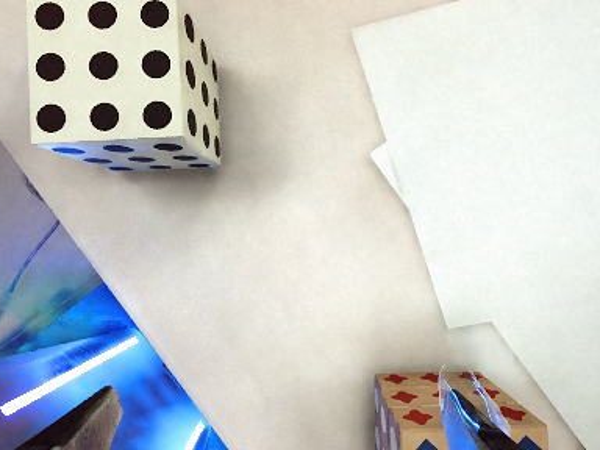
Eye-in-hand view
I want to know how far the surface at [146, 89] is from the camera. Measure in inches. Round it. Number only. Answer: 6
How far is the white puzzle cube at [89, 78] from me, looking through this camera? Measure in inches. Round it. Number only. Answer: 6
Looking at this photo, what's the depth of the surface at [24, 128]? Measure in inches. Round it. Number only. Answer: 8
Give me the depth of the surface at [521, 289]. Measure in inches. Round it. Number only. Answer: 7
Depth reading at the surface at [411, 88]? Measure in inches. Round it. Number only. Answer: 8
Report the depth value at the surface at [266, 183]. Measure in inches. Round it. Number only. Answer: 8
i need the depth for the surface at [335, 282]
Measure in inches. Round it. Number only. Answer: 8
